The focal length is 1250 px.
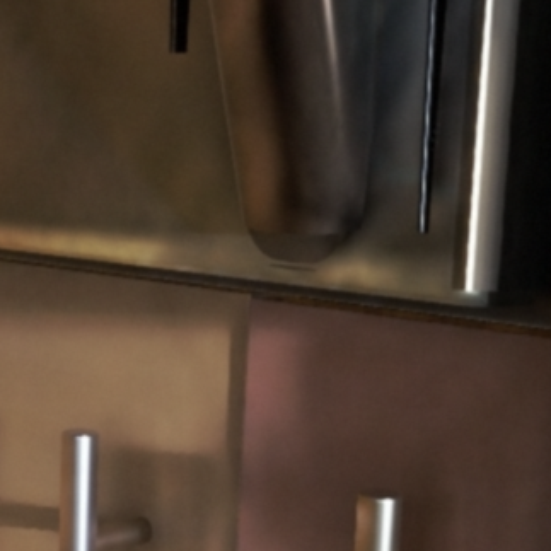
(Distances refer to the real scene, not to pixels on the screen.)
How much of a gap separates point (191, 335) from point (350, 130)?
0.22m

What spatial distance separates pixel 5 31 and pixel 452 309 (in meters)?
0.12

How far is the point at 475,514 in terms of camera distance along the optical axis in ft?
1.13

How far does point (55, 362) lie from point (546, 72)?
0.30 metres

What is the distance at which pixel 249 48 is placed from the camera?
21.7cm

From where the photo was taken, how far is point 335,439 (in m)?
0.38

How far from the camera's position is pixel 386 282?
217mm

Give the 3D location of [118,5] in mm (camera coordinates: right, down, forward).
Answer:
(-31, -54, 261)

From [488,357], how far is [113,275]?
0.529 ft

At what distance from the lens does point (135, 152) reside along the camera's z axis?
0.26 meters

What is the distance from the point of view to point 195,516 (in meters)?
0.43

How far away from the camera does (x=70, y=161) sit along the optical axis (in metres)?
0.27

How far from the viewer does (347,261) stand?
22.2 centimetres

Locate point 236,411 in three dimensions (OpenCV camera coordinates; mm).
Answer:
(-13, 45, 412)

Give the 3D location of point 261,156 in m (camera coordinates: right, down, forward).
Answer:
(-0.002, -0.021, 0.223)

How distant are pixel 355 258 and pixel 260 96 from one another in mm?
32

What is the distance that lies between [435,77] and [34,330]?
11.83 inches

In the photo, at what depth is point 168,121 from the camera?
252 millimetres
